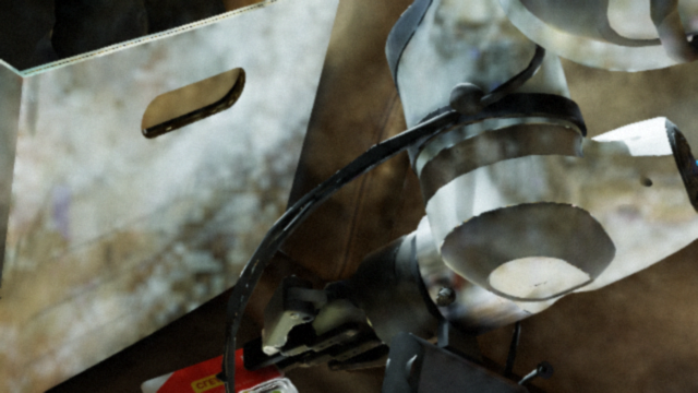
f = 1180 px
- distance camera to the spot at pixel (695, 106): 0.766 m
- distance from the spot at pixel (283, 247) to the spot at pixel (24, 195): 0.340 m
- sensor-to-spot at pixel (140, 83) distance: 0.745 m
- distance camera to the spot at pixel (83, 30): 0.874 m
